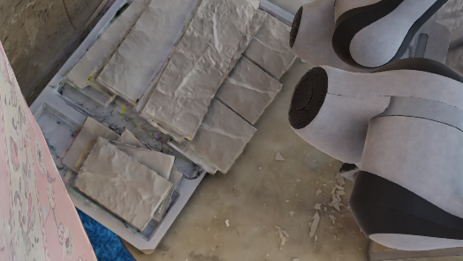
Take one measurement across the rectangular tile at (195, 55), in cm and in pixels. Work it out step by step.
Real span: about 10.3 cm
Edges: (176, 46), (226, 71)
Apparent span = sqrt((226 - 176)^2 + (71 - 46)^2) = 56 px
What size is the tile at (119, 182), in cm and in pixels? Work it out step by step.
Real span: about 15.0 cm
Edges: (85, 160), (158, 208)
Apparent span = sqrt((158 - 85)^2 + (208 - 160)^2) = 87 px
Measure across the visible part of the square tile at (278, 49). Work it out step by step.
Real span: about 9.1 cm
Edges: (254, 34), (295, 61)
Apparent span = sqrt((295 - 254)^2 + (61 - 34)^2) = 49 px
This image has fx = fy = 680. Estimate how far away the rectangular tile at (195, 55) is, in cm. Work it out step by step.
Depth = focal length * real span / apparent span = 680 * 10.3 / 56 = 125.1 cm
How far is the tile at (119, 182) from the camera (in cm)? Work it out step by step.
Depth = focal length * real span / apparent span = 680 * 15.0 / 87 = 117.2 cm
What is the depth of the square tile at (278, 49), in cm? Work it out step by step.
Depth = focal length * real span / apparent span = 680 * 9.1 / 49 = 126.3 cm
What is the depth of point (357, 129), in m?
0.686
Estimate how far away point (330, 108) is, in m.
0.668
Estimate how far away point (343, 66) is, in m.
1.037
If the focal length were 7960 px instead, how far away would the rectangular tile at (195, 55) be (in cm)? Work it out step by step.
Depth = focal length * real span / apparent span = 7960 * 10.3 / 56 = 1464.1 cm
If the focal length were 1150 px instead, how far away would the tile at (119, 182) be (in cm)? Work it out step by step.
Depth = focal length * real span / apparent span = 1150 * 15.0 / 87 = 198.3 cm
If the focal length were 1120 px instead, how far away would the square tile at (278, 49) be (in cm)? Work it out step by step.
Depth = focal length * real span / apparent span = 1120 * 9.1 / 49 = 208.0 cm
